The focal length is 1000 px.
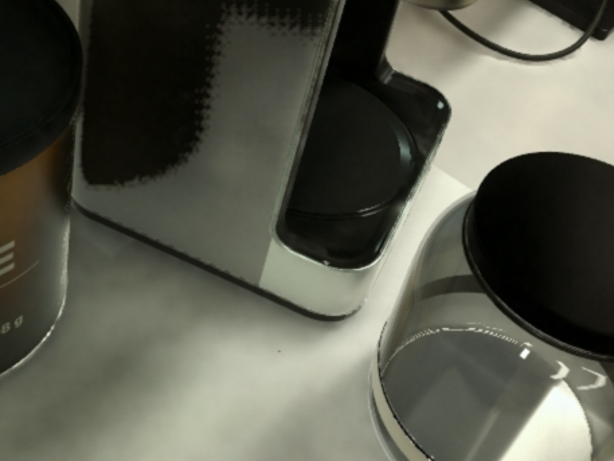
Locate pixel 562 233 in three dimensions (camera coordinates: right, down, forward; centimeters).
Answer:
(11.8, 0.1, 46.3)

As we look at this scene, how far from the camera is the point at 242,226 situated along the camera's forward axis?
1.886ft

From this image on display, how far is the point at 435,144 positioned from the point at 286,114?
7.13 inches

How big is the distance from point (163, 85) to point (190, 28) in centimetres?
4.2

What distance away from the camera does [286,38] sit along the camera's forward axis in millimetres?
481

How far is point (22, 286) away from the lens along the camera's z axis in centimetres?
49.5

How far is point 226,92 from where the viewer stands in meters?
0.516

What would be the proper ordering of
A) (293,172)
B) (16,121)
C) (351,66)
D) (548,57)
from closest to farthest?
1. (16,121)
2. (293,172)
3. (351,66)
4. (548,57)

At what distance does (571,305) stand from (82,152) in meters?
0.300

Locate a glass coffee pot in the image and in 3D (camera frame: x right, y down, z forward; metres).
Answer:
[523,342], at (0.096, 0.050, 0.446)

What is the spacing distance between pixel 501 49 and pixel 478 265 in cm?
66.0

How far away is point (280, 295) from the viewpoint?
0.600m

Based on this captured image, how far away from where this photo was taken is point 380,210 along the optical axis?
0.614 meters

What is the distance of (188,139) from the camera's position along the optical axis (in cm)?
54.7

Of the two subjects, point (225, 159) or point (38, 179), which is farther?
point (225, 159)

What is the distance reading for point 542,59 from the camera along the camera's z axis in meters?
1.078

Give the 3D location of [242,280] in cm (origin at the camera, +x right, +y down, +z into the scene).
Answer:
(-3.9, 3.0, 60.5)

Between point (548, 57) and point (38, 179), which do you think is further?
point (548, 57)
